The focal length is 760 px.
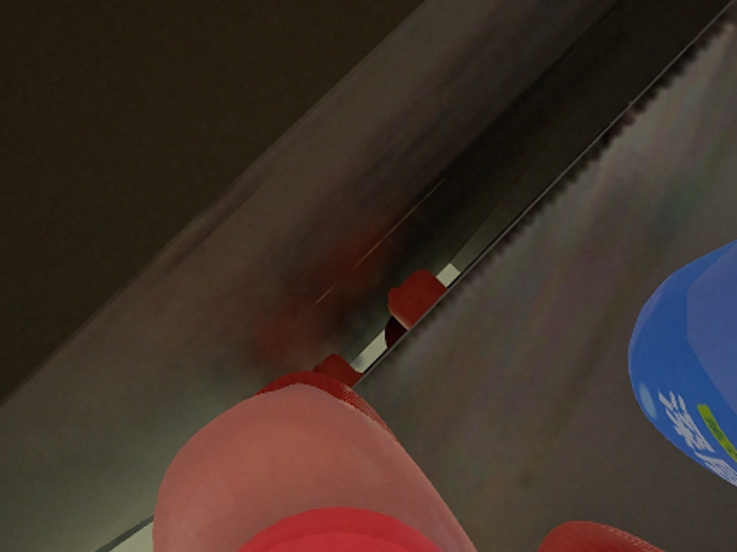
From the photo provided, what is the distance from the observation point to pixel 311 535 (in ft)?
0.281

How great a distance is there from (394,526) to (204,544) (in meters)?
0.027

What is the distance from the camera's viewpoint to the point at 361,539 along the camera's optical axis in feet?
0.281

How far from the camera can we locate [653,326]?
26.2cm

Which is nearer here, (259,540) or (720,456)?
(259,540)

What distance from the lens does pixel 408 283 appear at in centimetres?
37.8

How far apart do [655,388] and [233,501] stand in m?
0.196

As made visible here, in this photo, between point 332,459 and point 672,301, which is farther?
point 672,301

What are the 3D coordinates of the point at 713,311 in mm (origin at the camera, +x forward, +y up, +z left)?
(216, -10, -97)

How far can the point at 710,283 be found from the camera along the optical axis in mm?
224

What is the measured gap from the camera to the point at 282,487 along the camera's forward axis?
10.0 centimetres

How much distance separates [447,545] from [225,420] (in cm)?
3.7

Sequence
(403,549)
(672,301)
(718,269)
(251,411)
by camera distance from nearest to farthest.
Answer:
(403,549)
(251,411)
(718,269)
(672,301)

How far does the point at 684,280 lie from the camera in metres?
0.254

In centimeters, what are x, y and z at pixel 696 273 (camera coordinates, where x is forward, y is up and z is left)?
(24.7, 0.1, -10.6)

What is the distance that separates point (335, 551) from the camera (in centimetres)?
8.5

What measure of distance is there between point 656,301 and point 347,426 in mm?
193

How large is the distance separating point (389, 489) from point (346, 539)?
0.018 metres

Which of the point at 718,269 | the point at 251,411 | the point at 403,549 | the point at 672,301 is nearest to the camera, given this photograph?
the point at 403,549

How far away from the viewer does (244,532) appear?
9.7 cm

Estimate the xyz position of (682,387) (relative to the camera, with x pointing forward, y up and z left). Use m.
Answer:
(0.235, -0.034, -0.096)

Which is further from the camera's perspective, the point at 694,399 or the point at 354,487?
the point at 694,399
